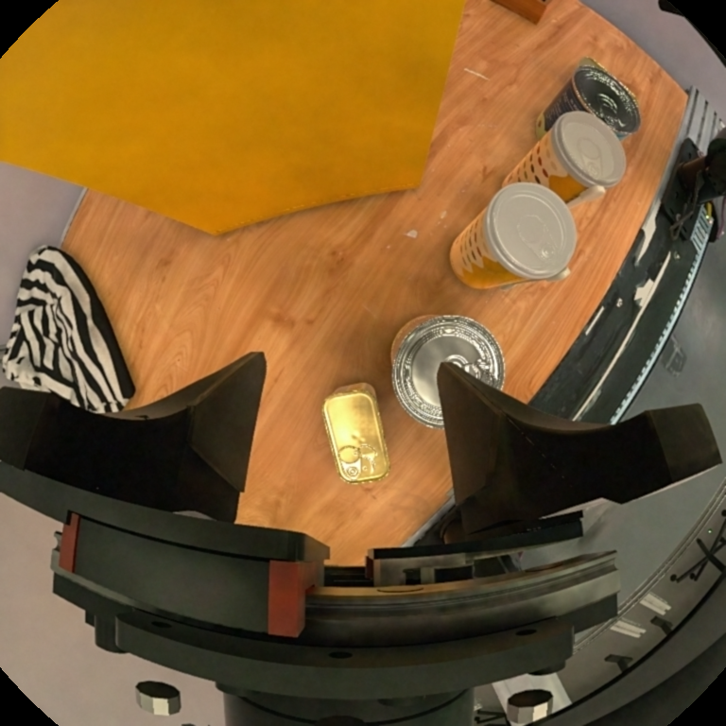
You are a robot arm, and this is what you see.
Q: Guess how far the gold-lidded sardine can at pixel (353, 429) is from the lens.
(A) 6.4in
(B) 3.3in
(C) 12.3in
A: C
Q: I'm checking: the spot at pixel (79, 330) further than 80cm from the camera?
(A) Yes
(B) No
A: B
